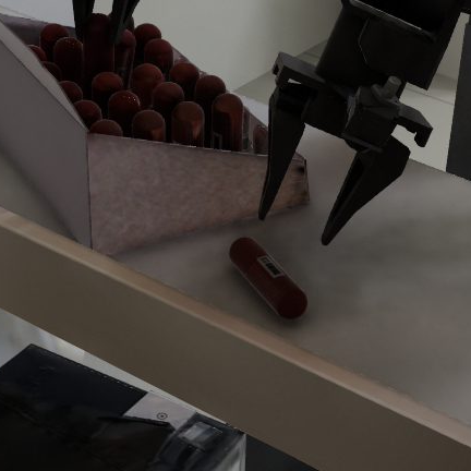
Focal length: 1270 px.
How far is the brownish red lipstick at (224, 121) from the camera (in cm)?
83.3
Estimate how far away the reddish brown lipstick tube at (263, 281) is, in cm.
84.7
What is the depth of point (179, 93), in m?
0.872
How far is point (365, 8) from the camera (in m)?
0.794
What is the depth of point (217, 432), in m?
1.304
